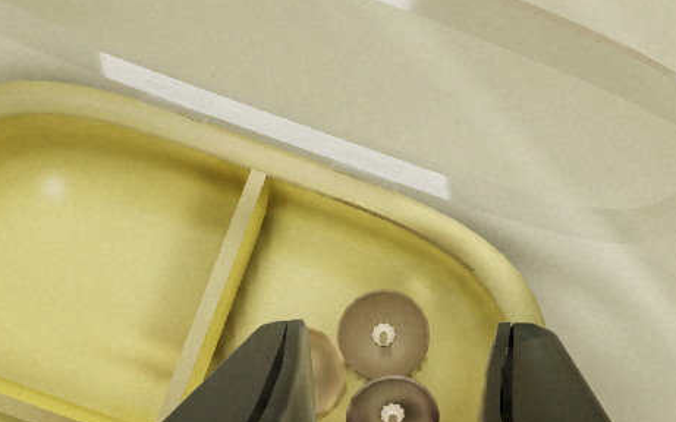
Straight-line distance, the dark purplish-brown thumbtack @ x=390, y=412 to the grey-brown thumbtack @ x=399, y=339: 0.8 cm.
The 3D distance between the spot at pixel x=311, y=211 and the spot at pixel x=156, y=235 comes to 1.8 cm.
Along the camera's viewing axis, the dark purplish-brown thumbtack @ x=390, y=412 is 14.8 cm out.
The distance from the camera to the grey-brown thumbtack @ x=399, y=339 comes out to 15.0 cm.
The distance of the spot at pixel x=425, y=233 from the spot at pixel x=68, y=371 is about 4.4 cm.
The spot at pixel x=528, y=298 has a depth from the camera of 13.9 cm.
